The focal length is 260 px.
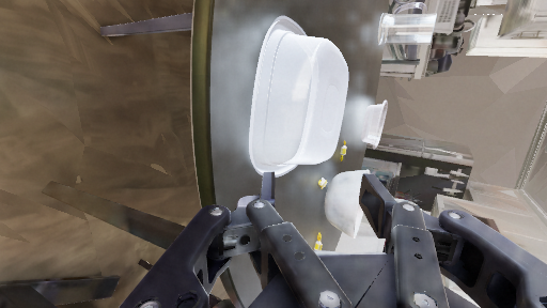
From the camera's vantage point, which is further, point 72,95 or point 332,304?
point 72,95

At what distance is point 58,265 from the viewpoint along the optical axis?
82.3 cm

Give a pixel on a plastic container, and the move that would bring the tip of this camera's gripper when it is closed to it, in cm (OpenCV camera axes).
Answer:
(312, 103), offset (0.9, -6.6, 7.5)

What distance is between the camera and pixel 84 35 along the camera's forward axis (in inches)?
30.16

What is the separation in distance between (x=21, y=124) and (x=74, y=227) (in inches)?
13.85

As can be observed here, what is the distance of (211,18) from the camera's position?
0.189 meters

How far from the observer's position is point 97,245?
924mm

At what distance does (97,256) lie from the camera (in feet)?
3.056

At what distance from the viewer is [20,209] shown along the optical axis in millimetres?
712

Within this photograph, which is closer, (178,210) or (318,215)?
(318,215)

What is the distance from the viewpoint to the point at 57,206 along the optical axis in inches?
31.04

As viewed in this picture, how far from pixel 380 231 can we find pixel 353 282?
0.195 ft

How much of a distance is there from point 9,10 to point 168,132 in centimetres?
57.1

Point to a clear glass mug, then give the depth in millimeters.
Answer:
(391,25), 823 millimeters

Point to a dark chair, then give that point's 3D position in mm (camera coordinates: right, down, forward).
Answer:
(133, 28), at (-391, -350, 730)

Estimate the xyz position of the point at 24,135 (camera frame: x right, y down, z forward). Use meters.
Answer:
(-0.655, -0.049, 0.688)

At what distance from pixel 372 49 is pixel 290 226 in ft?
2.795

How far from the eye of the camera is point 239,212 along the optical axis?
0.405 feet

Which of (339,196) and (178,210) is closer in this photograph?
(339,196)

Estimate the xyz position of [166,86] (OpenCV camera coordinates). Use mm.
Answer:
(-429, -271, 1047)
